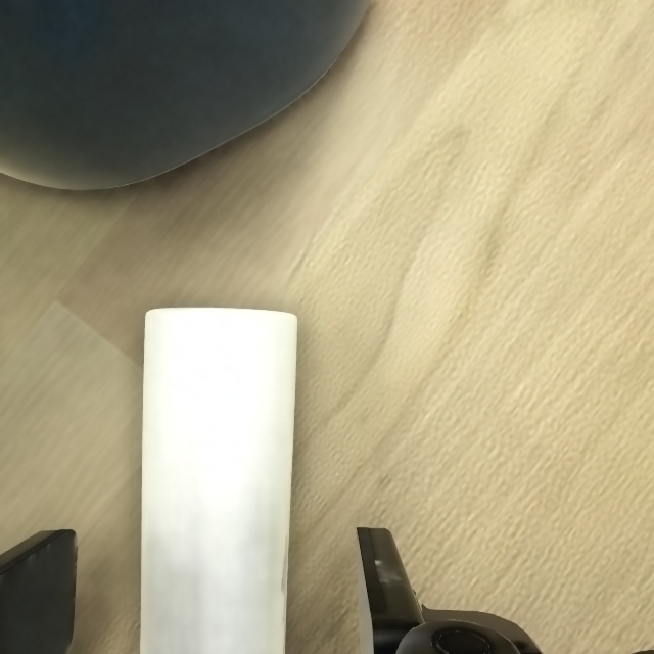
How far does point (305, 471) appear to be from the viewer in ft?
0.411

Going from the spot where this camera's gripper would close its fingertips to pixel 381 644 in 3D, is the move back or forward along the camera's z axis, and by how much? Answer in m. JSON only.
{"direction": "back", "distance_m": 0.039}

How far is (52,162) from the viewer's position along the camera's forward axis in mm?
105

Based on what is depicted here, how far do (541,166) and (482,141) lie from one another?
0.052ft

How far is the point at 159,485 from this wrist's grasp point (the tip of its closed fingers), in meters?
0.022

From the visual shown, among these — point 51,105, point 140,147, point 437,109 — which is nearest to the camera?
point 51,105

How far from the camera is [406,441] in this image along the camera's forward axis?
125mm

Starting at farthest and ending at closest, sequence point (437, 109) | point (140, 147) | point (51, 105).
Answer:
point (437, 109) > point (140, 147) > point (51, 105)

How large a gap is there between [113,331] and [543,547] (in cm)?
11.8

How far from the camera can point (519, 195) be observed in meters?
0.128

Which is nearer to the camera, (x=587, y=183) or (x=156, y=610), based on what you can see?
(x=156, y=610)

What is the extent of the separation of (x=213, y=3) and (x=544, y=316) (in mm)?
98

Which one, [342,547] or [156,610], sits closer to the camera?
[156,610]

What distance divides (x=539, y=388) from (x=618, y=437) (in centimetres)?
2.3

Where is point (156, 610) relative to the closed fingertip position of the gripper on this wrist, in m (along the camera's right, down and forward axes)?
(-0.013, 0.006, 0.003)

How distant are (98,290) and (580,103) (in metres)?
0.130

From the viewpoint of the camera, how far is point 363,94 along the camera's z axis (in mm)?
129

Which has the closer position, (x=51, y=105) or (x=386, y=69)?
(x=51, y=105)

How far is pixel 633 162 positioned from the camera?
12.8 cm

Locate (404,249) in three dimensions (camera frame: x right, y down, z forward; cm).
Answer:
(1.9, -1.9, 12.8)

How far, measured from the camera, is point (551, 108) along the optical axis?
0.129 m

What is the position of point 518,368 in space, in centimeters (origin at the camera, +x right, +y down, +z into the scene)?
(4.7, 1.0, 12.6)

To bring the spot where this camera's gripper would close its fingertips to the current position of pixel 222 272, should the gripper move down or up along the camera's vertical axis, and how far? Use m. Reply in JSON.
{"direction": "up", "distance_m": 0.061}

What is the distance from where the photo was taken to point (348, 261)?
127mm

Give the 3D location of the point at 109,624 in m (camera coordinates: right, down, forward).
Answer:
(-0.053, 0.072, 0.124)

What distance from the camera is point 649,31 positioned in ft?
0.425

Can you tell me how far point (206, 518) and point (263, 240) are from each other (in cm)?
6.6
